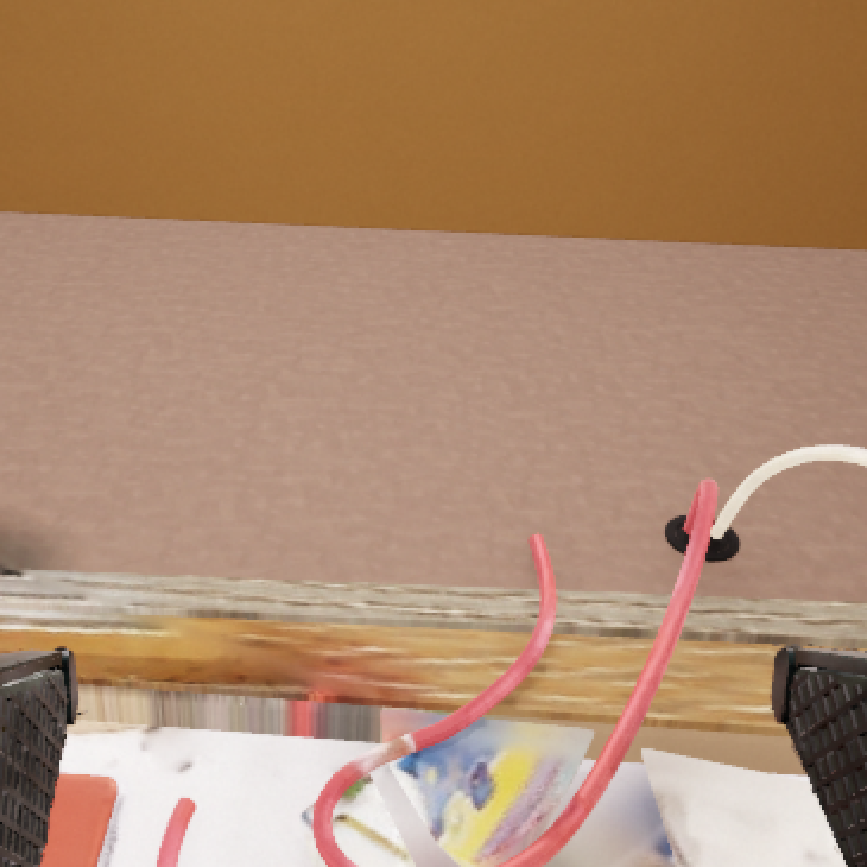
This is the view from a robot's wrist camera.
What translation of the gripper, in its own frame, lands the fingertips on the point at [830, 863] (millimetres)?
right 123, down 138, forward 160

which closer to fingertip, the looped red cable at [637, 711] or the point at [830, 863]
looped red cable at [637, 711]

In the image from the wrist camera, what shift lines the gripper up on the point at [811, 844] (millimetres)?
right 120, down 136

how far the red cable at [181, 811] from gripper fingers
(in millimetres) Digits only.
224

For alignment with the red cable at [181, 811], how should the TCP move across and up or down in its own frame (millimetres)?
left 41, down 133

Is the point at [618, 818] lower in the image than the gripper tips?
yes

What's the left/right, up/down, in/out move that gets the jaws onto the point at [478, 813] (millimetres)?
right 35, down 125, forward 162

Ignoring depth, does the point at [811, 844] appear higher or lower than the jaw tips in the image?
lower

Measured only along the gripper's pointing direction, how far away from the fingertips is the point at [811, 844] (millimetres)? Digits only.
165

